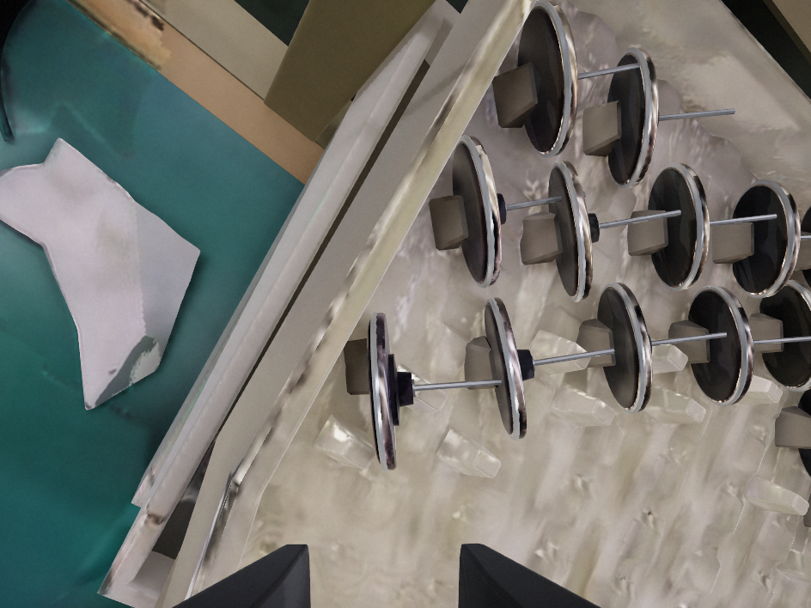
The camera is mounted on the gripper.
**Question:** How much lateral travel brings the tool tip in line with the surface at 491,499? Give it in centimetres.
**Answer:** 3.3 centimeters right, approximately.

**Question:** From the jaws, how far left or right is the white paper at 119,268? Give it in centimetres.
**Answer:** Best guess: 13.1 centimeters left.

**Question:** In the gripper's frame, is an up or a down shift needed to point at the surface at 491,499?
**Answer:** To aim directly at the surface at 491,499, the end effector must shift, in its own frame, down.

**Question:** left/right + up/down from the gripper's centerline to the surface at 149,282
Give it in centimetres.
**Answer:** Needs 11.8 centimeters left and 1.9 centimeters up to point at the surface at 149,282.

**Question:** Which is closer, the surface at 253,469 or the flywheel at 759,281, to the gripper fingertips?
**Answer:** I'd say the surface at 253,469.

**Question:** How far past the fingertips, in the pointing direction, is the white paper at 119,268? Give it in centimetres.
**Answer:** Approx. 21.4 centimeters.

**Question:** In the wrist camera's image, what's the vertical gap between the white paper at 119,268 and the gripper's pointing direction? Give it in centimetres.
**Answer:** I'd say 2.6 centimeters up.

